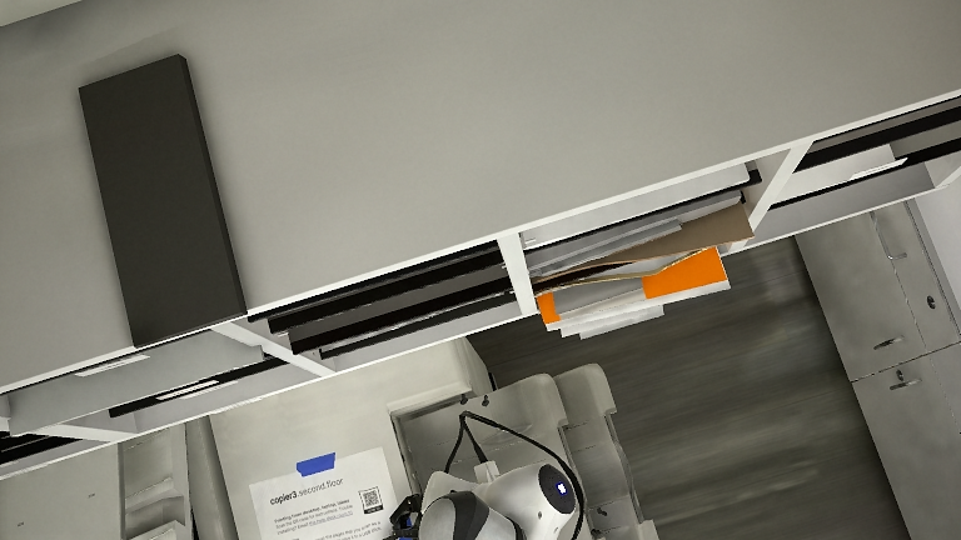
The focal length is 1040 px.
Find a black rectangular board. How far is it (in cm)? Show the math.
Location: (198, 270)
Edges: (128, 71), (191, 331)
Span in pixels = sqrt((191 - 128)^2 + (331 - 71)^2) = 268 px
True span: about 23.0 cm
Depth = focal length * true span / span in pixels = 1040 * 23.0 / 268 = 89.3 cm
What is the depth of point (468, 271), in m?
0.961
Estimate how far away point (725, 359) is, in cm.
255.4
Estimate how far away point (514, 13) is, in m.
0.859
